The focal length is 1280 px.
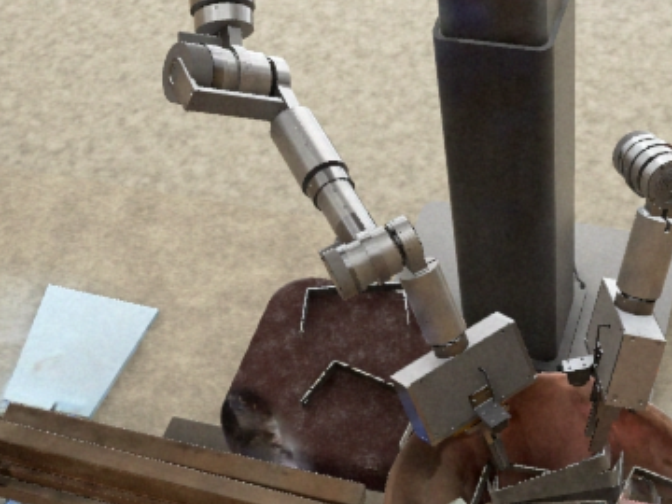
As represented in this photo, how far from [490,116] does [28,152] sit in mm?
1318

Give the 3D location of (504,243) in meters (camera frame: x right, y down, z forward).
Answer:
(0.256, -0.013, 1.939)

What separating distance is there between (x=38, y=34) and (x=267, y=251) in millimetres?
933

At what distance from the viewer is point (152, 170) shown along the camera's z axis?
8.660 feet

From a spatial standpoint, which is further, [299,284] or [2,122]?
[2,122]

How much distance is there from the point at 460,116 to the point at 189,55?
43.2cm

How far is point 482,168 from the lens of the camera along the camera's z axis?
182.6cm

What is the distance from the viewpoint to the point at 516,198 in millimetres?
1852

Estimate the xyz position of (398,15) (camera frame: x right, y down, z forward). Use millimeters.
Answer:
(139, -525, 2845)

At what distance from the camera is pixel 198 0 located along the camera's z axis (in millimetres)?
1555

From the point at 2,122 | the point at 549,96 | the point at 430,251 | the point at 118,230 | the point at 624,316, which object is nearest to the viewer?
the point at 624,316

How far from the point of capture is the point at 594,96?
2.597 m

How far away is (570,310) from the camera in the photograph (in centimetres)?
220.5

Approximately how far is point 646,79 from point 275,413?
1.271 meters

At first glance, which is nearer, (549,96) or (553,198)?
(549,96)

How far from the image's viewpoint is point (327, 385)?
1739 mm

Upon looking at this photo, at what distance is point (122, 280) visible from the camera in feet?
8.058
